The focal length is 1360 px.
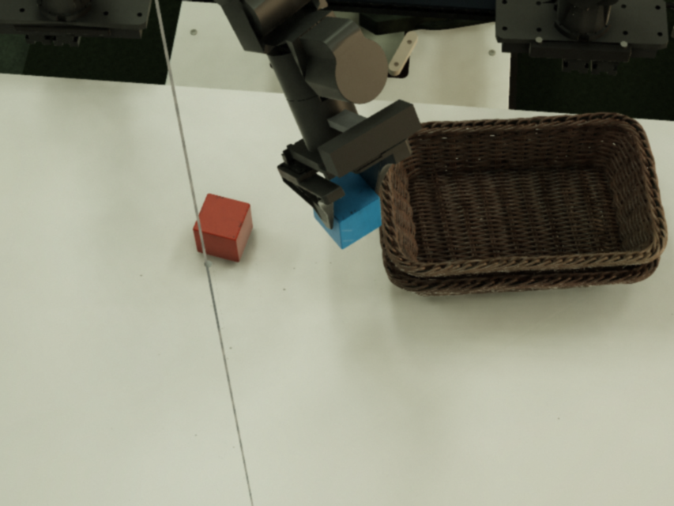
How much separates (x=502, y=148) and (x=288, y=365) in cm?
34.8

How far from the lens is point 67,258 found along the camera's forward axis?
1537mm

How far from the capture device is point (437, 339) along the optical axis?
1.480m

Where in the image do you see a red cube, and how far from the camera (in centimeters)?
[222, 217], 150.3 centimeters

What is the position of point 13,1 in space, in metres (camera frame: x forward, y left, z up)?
(1.620, 0.384, 0.299)

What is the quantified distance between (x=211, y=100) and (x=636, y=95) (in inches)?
46.15

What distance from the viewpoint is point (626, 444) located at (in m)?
1.416

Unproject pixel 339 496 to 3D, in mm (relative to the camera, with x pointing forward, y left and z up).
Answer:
(1392, -2, -249)

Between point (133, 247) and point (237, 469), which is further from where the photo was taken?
point (133, 247)

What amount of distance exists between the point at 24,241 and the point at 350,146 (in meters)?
0.520

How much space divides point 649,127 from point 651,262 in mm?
234

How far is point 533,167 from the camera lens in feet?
5.063

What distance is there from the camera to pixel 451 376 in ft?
4.783

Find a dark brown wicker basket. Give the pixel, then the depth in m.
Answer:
(397,238), 1.432 m

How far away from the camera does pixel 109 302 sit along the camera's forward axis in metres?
1.508

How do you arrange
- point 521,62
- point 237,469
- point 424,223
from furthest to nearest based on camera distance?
point 521,62 → point 424,223 → point 237,469

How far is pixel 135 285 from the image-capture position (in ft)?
4.983

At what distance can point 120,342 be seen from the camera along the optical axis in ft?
4.866

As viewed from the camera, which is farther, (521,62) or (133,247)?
(521,62)
